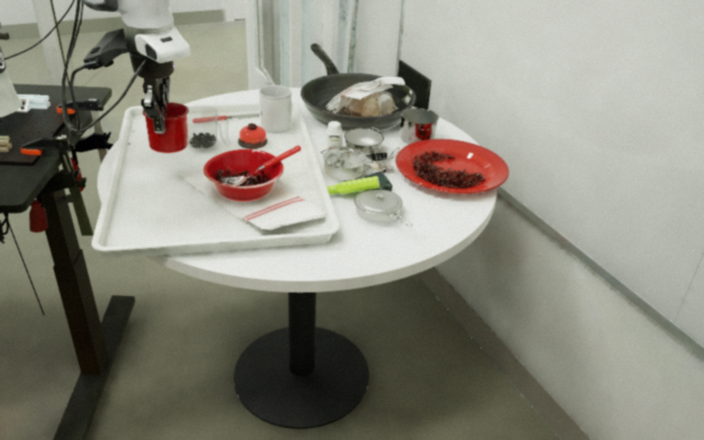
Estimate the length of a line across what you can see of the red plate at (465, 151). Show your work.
Physical size ≈ 25.8 cm
Edges: (396, 158), (508, 174)
Size in the image = sqrt((508 - 396)^2 + (174 - 158)^2) = 113 px
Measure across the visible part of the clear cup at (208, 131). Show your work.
Physical size ≈ 10.8 cm
Edges: (207, 105), (209, 149)
Size in the image = sqrt((209 - 207)^2 + (149 - 105)^2) = 44 px
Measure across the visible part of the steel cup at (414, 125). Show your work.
Physical size ≈ 8.7 cm
Edges: (400, 125), (436, 127)
Size in the image = sqrt((436 - 400)^2 + (127 - 125)^2) = 36 px
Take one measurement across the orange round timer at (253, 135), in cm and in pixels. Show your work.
Physical size ≈ 6.5 cm
Edges: (239, 135), (266, 135)
Size in the image = 266 - 239 = 27 px
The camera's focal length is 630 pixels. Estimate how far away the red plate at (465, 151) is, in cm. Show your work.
Depth = focal length * physical size / size in the image = 630 * 25.8 / 113 = 143.8 cm
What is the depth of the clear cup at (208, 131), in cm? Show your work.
Depth = focal length * physical size / size in the image = 630 * 10.8 / 44 = 154.6 cm
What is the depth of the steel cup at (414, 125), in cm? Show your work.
Depth = focal length * physical size / size in the image = 630 * 8.7 / 36 = 152.2 cm
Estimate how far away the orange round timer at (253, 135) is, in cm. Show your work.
Depth = focal length * physical size / size in the image = 630 * 6.5 / 27 = 151.7 cm
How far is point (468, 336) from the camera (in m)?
2.058
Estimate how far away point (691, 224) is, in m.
1.212
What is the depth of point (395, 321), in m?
2.105
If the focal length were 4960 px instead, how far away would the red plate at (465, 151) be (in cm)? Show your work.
Depth = focal length * physical size / size in the image = 4960 * 25.8 / 113 = 1132.5 cm
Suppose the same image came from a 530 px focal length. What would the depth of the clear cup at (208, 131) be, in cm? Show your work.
Depth = focal length * physical size / size in the image = 530 * 10.8 / 44 = 130.1 cm
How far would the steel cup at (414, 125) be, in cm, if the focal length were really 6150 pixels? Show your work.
Depth = focal length * physical size / size in the image = 6150 * 8.7 / 36 = 1486.2 cm
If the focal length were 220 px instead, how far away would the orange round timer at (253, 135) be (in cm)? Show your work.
Depth = focal length * physical size / size in the image = 220 * 6.5 / 27 = 53.0 cm
